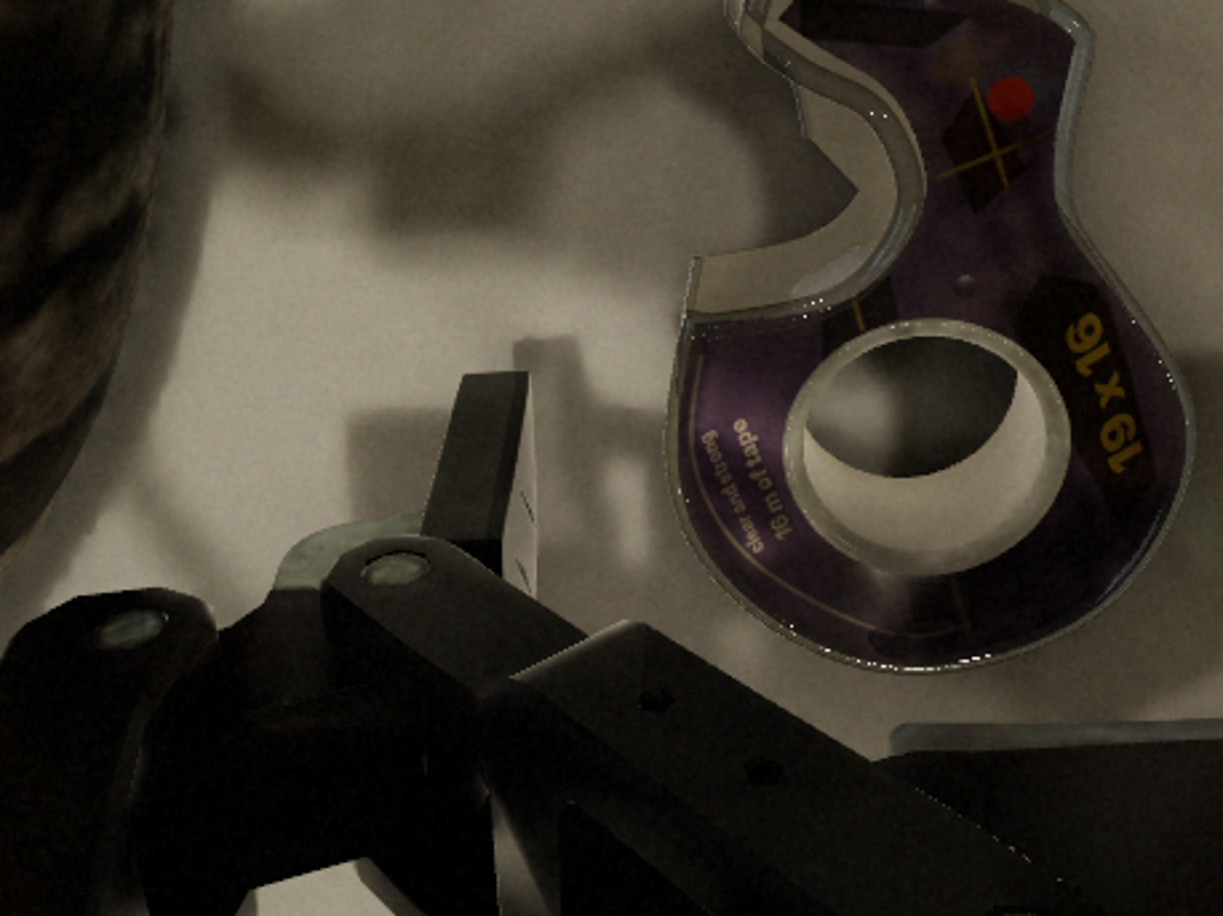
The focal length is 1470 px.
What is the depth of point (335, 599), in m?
0.107
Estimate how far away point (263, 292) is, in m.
0.177
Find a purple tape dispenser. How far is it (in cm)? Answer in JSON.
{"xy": [981, 198], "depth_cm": 14.5}
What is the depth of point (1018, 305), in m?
0.148
